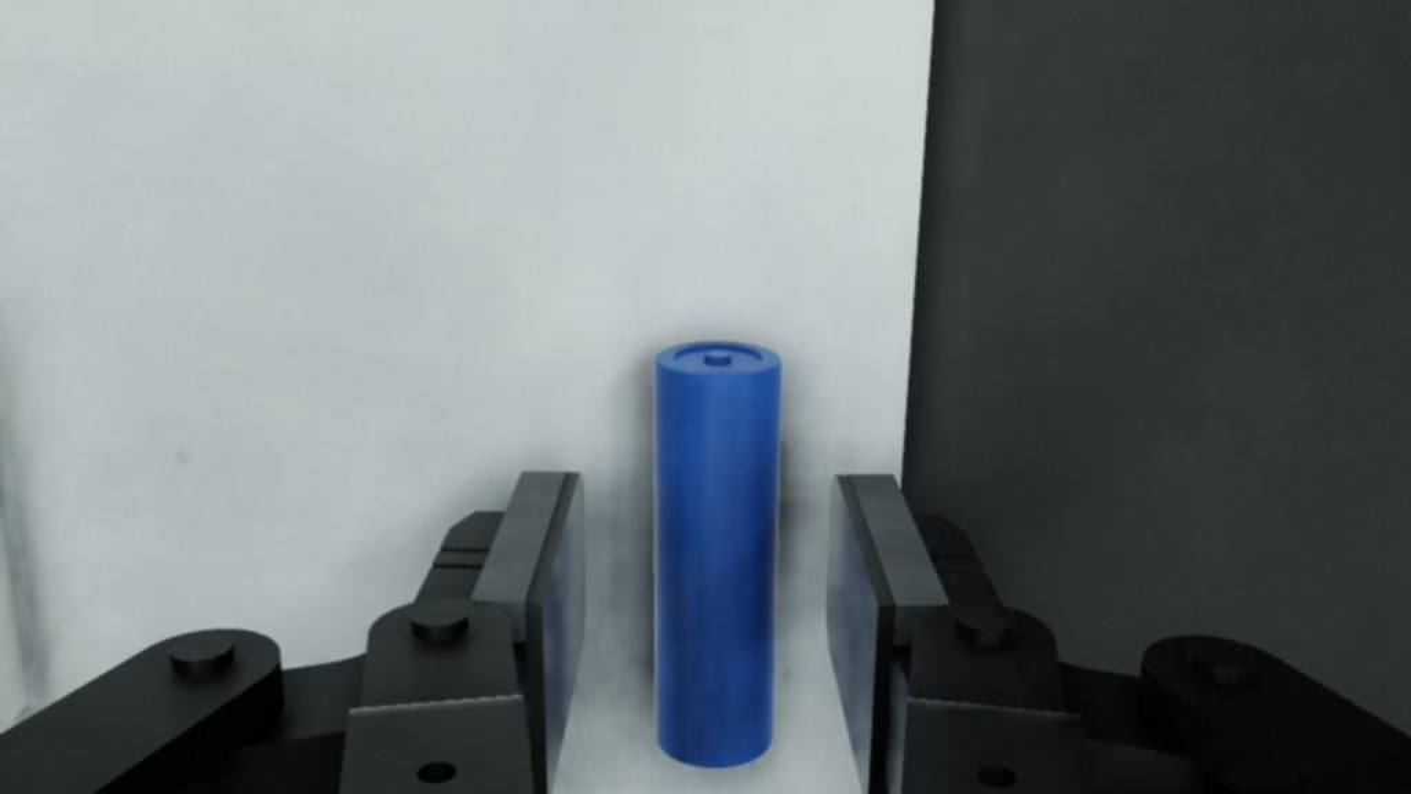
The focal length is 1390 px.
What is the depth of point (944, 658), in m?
0.115
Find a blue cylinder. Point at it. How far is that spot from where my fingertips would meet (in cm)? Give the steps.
Where the fingertips would meet: at (707, 572), depth ≈ 15.9 cm
Blue cylinder: at (700, 596), depth ≈ 16.0 cm
Ahead = object depth − fingertip depth = 16.0 − 15.9 = 0.1 cm
Right of the fingertips ≈ -0.1 cm
Down from the fingertips ≈ 0.3 cm
Distance = √(ahead² + right² + down²) = √(0.1² + (-0.1)² + 0.3²) = 0.3 cm
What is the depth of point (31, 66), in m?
0.156
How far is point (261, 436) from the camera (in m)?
0.170
